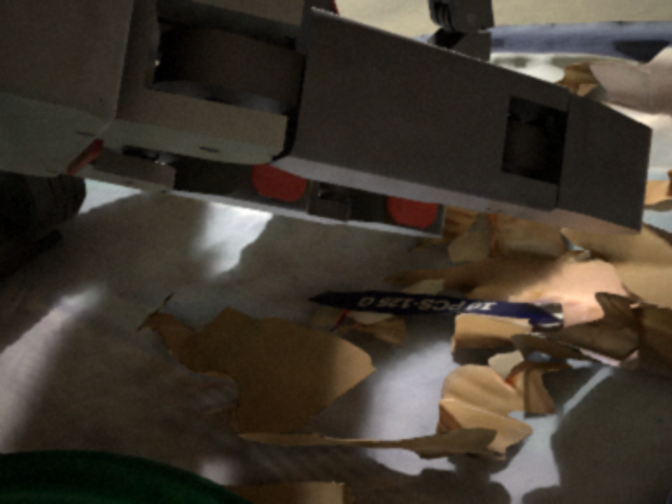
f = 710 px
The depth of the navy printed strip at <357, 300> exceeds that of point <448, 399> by 9.0cm.
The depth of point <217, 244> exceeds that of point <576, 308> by 16.7cm.
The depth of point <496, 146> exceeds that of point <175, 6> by 3.0cm.
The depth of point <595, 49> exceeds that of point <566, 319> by 20.5cm.
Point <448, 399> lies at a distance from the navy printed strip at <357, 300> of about 10.0cm.
